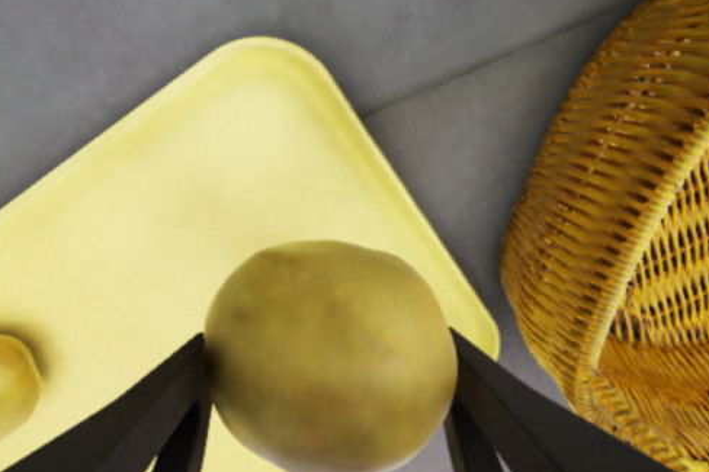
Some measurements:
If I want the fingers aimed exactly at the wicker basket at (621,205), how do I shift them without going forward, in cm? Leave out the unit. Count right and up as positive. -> 10.6, 1.0
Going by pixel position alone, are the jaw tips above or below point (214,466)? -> above
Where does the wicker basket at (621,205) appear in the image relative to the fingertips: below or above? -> above
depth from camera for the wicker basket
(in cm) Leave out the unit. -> 16.4
